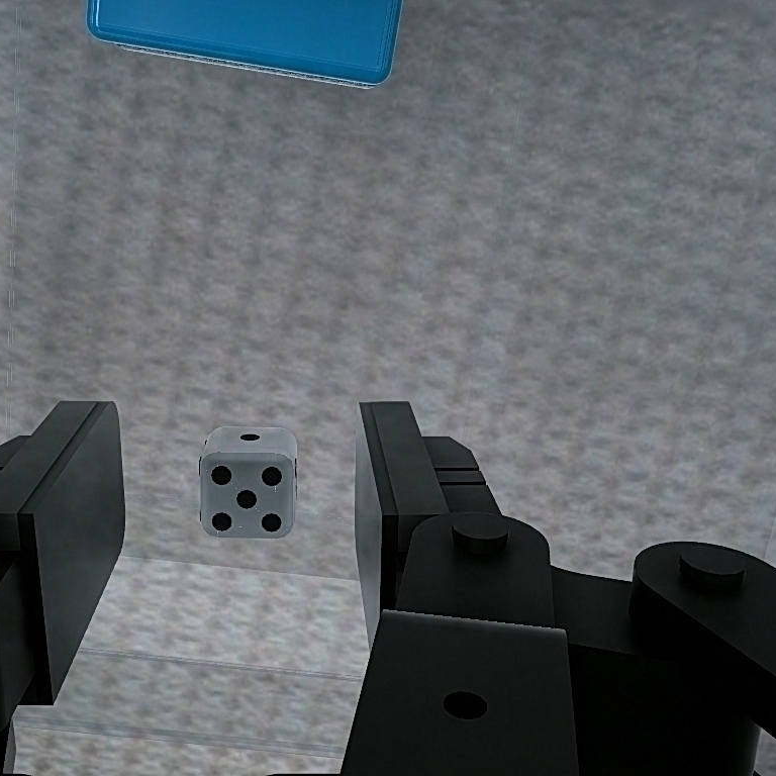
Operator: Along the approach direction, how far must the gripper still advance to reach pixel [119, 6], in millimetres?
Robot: That'd be 16 millimetres.
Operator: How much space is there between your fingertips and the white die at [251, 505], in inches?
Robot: Estimated at 0.9 inches.
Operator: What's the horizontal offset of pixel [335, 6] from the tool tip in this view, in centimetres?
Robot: It's 1.3 centimetres to the right.
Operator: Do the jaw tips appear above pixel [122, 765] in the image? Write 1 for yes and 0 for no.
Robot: 1.
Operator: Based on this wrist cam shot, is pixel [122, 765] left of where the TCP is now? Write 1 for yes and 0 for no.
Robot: 1
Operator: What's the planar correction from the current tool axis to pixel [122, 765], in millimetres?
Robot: It's 43 millimetres to the left and 133 millimetres down.
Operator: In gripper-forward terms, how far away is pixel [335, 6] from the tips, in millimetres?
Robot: 16 millimetres.
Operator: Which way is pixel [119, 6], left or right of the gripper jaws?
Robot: Left.
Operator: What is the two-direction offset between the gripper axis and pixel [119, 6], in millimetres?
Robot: The in-plane displacement from the gripper axis to pixel [119, 6] amounts to 15 millimetres to the left and 60 millimetres up.
